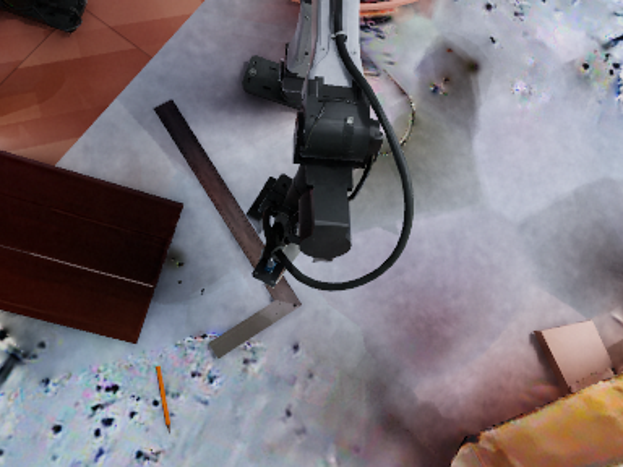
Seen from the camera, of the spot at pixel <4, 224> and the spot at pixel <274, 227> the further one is the spot at pixel <4, 224>.
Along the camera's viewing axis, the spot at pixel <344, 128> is 57.0 cm out.
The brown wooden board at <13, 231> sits 97.0 cm from the camera.
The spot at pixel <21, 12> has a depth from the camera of 102.1 cm.
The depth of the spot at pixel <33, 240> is 97.1 cm.
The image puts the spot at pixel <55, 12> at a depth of 102.9 cm.
